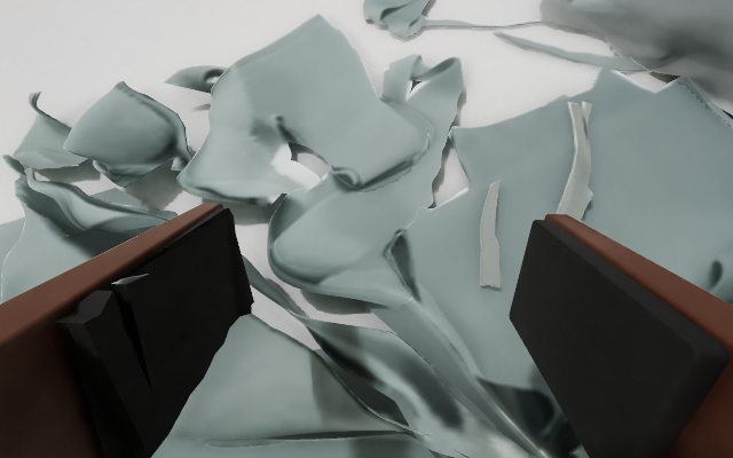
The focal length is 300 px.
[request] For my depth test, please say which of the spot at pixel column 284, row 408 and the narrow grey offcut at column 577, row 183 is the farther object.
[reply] the narrow grey offcut at column 577, row 183
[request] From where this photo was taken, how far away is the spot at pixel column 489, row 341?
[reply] about 11.4 centimeters
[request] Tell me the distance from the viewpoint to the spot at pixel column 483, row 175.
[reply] about 15.5 centimeters
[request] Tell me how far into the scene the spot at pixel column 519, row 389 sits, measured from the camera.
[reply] about 10.7 centimeters
